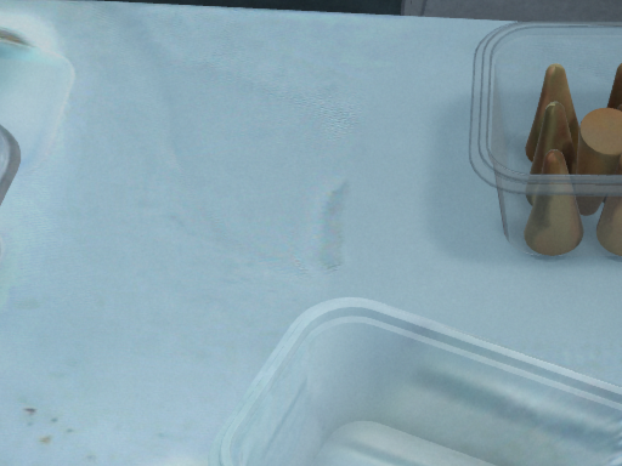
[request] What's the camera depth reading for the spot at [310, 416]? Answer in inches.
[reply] The spot at [310, 416] lies at roughly 26.9 inches from the camera.
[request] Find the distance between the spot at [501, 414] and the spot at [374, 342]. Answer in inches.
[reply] The segment joining the spot at [501, 414] and the spot at [374, 342] has a length of 1.5 inches.
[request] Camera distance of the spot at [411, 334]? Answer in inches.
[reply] The spot at [411, 334] appears at a camera distance of 26.4 inches.
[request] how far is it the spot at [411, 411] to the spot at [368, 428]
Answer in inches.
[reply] The distance from the spot at [411, 411] to the spot at [368, 428] is 0.6 inches.
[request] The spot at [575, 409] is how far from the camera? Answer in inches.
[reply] The spot at [575, 409] appears at a camera distance of 25.9 inches.
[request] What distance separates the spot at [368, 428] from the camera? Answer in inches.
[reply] The distance between the lens and the spot at [368, 428] is 27.4 inches.
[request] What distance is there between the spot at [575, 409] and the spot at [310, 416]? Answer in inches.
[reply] Between the spot at [575, 409] and the spot at [310, 416], the distance is 2.9 inches.
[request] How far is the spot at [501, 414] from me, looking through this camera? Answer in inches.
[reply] The distance from the camera to the spot at [501, 414] is 26.4 inches.
